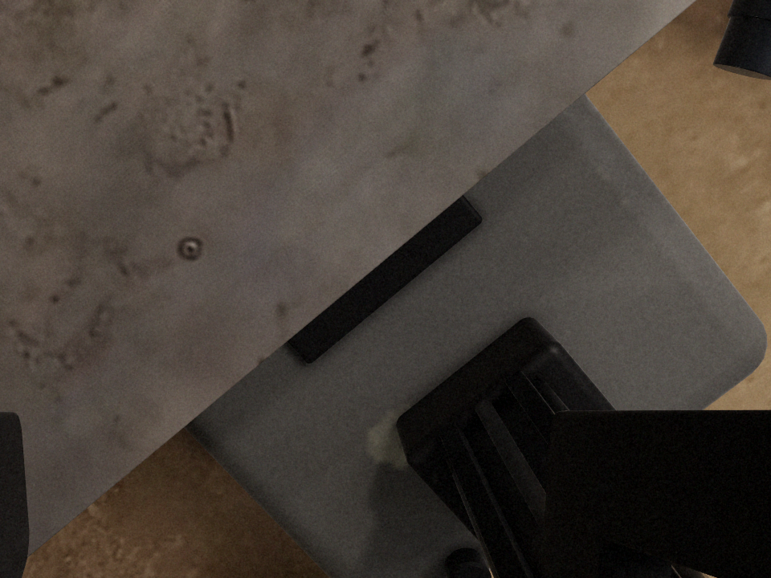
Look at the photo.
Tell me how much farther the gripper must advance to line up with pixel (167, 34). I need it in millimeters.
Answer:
approx. 246 mm
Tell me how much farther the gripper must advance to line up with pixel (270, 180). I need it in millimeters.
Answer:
approx. 247 mm
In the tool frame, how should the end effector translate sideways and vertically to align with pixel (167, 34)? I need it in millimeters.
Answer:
42 mm to the left and 50 mm up
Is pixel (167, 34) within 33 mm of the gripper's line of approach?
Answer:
no
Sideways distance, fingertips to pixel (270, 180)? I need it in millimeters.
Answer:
7 mm to the left
